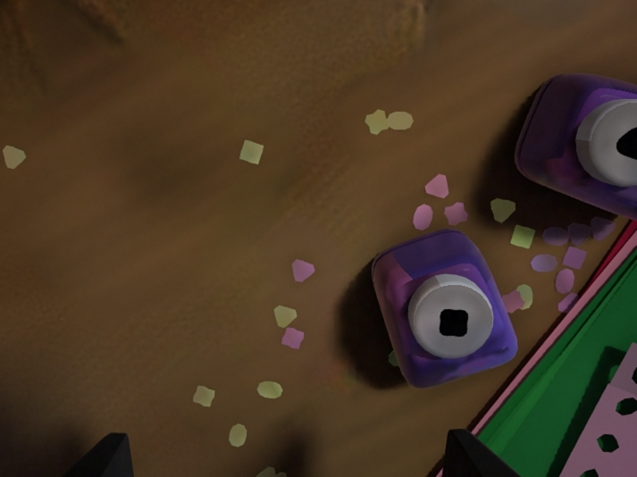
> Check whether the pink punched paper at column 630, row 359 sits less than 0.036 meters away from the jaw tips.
no
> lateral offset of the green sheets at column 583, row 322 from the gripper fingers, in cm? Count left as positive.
-6.9
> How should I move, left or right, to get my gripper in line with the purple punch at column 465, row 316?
right
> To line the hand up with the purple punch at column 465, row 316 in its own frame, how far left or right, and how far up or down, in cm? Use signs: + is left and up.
-3.3, 1.1
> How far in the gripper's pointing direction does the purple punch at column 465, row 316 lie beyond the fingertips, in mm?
24
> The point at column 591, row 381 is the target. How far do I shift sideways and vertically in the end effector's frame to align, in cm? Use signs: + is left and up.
-7.1, -1.9
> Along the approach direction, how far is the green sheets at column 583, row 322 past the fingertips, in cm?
4.7
